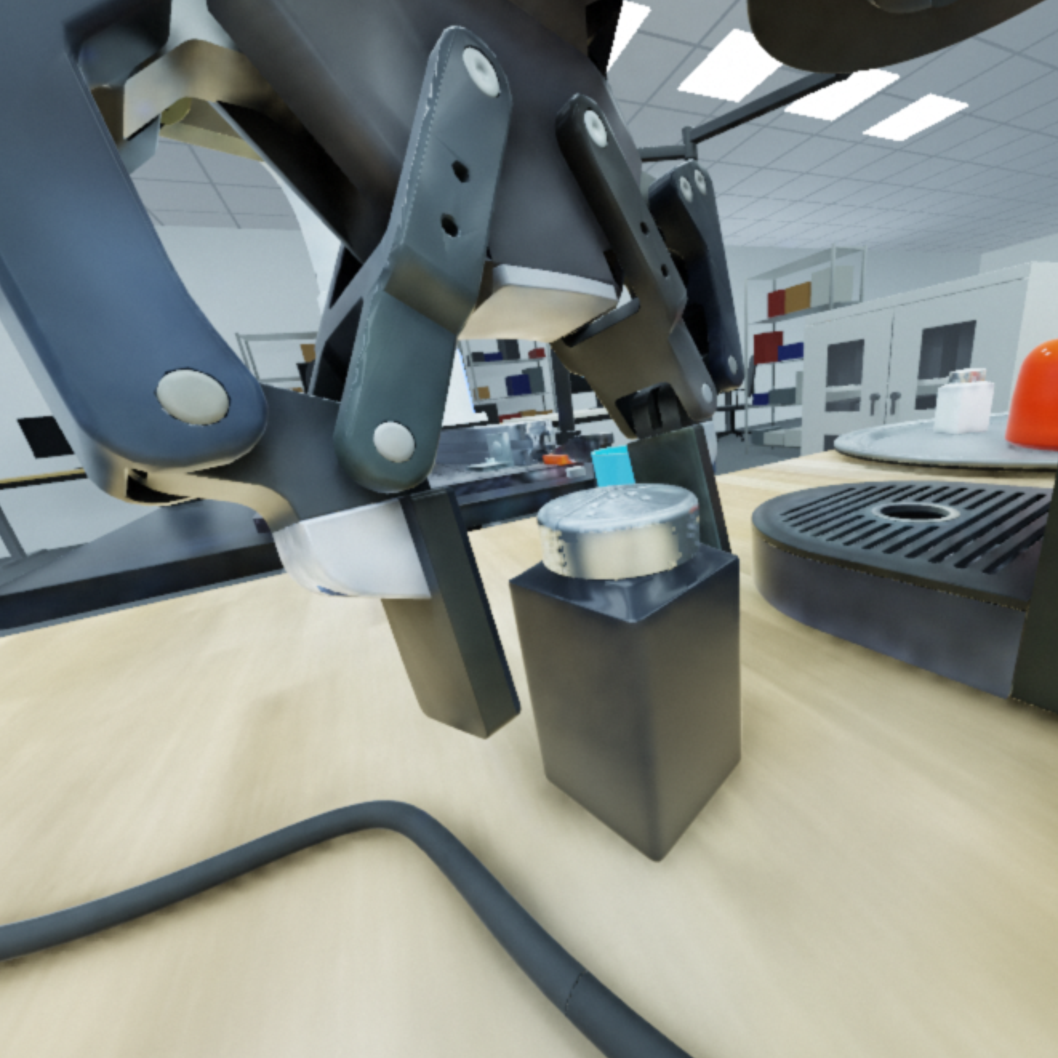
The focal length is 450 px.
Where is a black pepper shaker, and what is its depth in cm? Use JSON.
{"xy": [641, 618], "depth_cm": 7.1}
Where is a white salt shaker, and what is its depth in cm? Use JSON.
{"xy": [967, 386], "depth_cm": 47.3}
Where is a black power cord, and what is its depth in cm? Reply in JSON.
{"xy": [472, 881], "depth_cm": 8.1}
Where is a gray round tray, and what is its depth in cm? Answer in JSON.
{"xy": [927, 444], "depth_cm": 46.0}
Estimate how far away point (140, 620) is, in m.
0.245
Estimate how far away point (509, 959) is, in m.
0.075
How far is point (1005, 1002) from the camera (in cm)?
6.3
